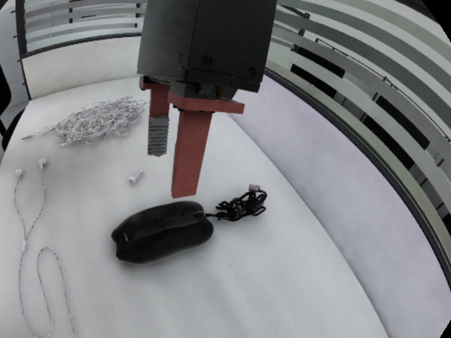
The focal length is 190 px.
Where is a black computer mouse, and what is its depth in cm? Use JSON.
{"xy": [146, 230], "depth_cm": 18.3}
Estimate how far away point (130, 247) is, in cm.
17.6
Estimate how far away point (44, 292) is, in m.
0.136
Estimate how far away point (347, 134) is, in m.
0.196
